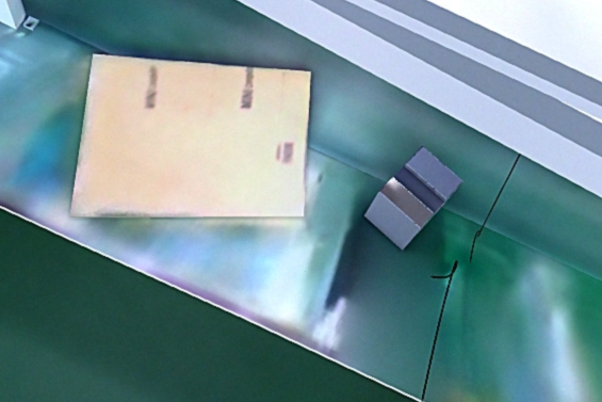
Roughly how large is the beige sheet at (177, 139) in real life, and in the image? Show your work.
Actual size ≈ 51.2 cm
Edge pixels: (81, 135), (306, 146)
Apparent size = √((306 - 81)² + (146 - 135)²) = 225 px
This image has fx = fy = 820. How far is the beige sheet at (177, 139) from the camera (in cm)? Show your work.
Distance = focal length × actual size / apparent size = 820 × 51.2 / 225 = 186.6 cm
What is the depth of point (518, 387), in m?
1.791
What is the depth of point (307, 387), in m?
2.473
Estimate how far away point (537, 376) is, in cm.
180.7
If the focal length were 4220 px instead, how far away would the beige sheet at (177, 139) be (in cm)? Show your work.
Distance = focal length × actual size / apparent size = 4220 × 51.2 / 225 = 960.3 cm
